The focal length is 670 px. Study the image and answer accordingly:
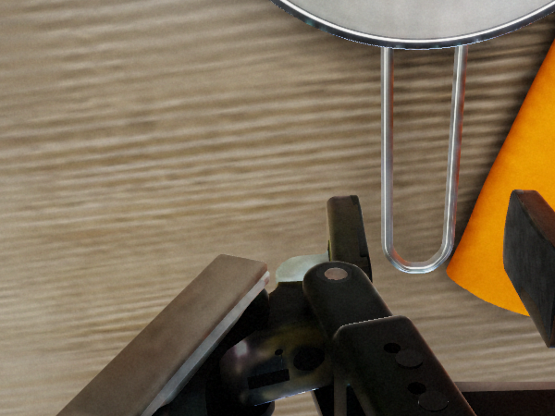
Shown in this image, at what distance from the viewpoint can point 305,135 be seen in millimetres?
214

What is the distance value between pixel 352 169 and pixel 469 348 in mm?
82

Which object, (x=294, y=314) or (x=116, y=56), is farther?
(x=116, y=56)

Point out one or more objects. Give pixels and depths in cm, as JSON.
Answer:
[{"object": "silver metal pan", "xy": [516, 9], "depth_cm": 17.4}]

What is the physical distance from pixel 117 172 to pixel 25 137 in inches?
1.22

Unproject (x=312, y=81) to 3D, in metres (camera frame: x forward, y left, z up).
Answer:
(0.207, -0.011, 0.039)

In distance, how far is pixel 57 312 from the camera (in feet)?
0.81

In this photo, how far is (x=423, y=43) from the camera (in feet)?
0.58

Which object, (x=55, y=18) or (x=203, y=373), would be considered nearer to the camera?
(x=203, y=373)

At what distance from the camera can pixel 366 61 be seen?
0.669 ft

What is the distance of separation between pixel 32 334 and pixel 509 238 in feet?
0.58

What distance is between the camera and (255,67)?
0.678ft

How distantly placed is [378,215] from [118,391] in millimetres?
146

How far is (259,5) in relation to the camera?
7.84 inches

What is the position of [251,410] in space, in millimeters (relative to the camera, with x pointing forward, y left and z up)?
(124, 5, -38)

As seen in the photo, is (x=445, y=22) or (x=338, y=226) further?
(x=445, y=22)

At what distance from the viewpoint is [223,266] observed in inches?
4.74

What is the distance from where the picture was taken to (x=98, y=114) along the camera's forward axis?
0.706 feet
